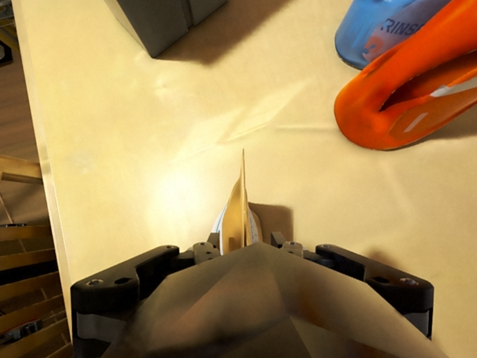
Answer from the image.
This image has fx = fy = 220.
TCP correction for the orange detergent bottle at (425,92):
222 mm to the right, 161 mm up
left/right shift for the point at (435,179):
329 mm to the right
the point at (86,125) separation from fingertips:
385 mm
distance from fingertips to the point at (316,129):
291 mm
the orange detergent bottle at (425,92) depth along approach from the jaw tips:
97 mm
